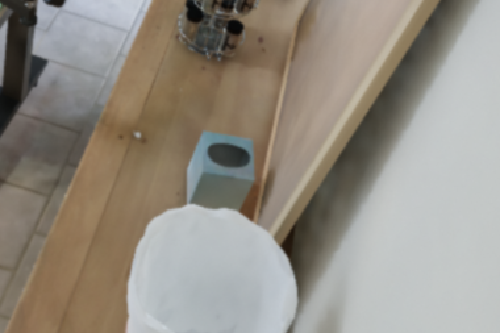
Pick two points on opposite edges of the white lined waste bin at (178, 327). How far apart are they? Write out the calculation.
True size ≈ 25.8 cm
Edges: (127, 296), (297, 296)
Size in pixels = 297 − 127 = 170 px
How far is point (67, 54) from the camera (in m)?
3.212
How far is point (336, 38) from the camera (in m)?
1.575
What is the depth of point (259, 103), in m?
1.986
